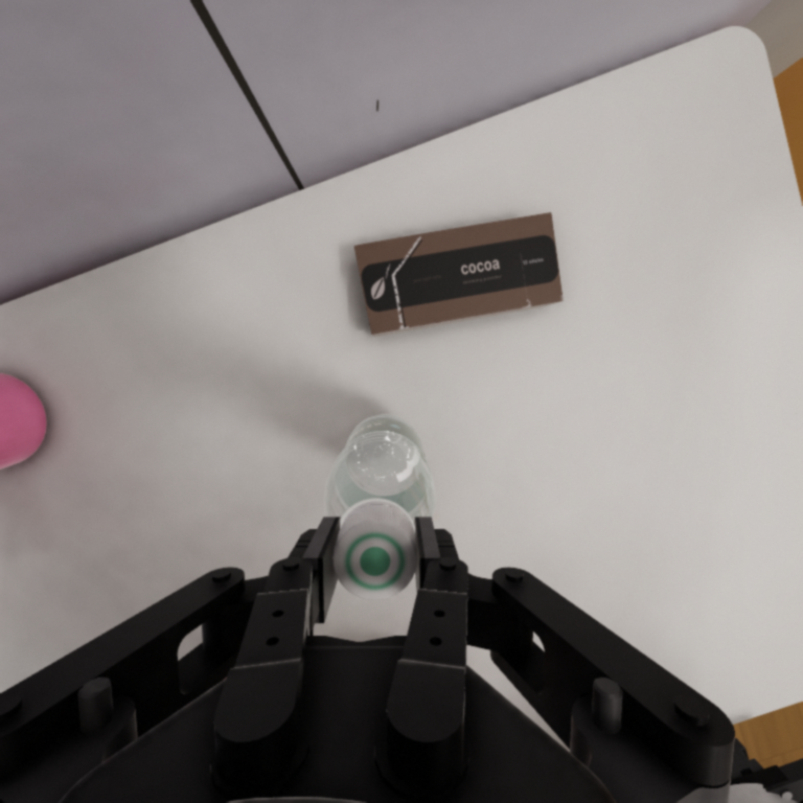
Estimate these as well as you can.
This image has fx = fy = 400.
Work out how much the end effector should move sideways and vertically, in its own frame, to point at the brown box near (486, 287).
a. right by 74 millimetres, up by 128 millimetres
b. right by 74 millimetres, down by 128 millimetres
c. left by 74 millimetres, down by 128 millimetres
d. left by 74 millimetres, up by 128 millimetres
a.
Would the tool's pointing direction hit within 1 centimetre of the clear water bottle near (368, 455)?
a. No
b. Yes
a.
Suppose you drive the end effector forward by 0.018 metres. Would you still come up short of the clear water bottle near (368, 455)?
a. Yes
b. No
a.
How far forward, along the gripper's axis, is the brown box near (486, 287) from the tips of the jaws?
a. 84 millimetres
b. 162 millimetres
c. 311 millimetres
b.
